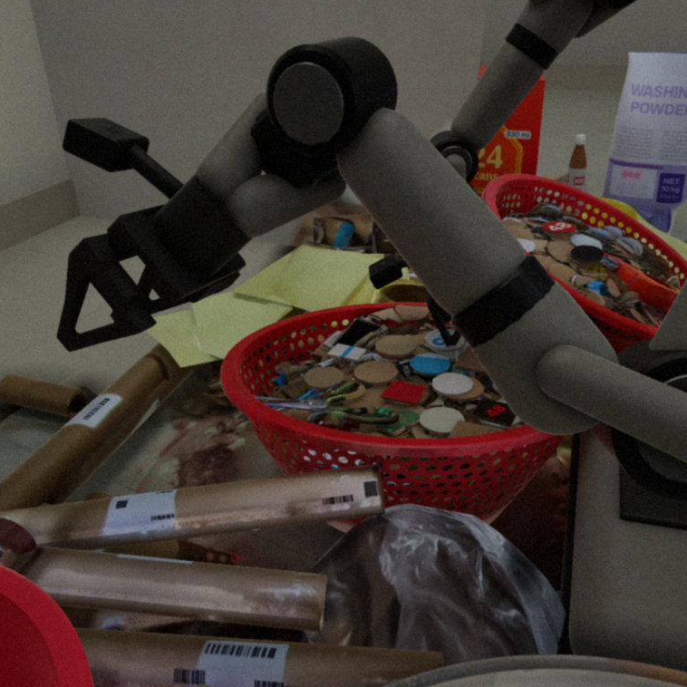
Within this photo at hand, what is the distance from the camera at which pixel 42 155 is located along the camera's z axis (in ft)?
6.766

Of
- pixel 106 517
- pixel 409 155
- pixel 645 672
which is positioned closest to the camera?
pixel 409 155

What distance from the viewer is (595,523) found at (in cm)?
74.4

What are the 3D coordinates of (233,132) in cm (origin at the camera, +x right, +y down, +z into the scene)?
(-7.2, -13.7, 49.7)

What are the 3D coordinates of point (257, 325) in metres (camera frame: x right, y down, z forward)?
(-0.148, -0.031, 1.326)

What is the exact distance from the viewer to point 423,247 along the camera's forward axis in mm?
445

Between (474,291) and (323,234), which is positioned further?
(323,234)

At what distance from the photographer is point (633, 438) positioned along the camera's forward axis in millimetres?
440

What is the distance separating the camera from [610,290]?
1.215 metres

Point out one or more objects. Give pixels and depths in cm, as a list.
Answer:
- long cardboard tube [356,490]: 77.0 cm
- plain white cardboard disc [445,386]: 100.7 cm
- red basket [639,228]: 145.6 cm

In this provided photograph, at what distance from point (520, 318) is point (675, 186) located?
1.482 m

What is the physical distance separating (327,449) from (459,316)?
39.0cm

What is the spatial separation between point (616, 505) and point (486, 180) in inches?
42.51

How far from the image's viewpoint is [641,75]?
5.471 feet

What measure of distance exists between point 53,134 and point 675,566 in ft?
6.339

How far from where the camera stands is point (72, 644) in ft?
1.567

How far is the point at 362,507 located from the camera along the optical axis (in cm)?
77.2

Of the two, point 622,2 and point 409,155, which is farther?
point 622,2
